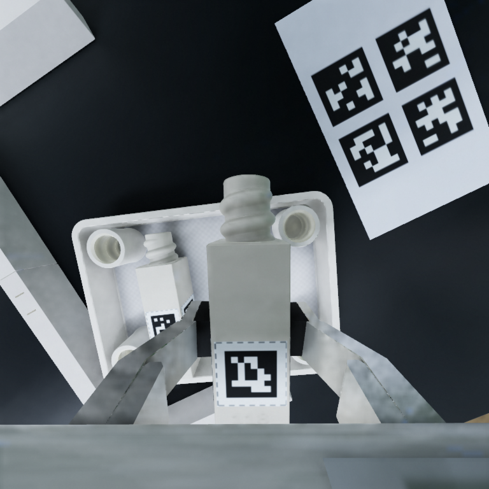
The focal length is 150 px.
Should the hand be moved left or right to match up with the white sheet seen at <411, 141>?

Right.

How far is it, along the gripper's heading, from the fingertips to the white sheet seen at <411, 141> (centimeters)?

9.1 centimeters.

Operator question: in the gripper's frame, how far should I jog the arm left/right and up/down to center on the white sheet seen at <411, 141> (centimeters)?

Right by 14.8 centimeters, up by 11.2 centimeters.

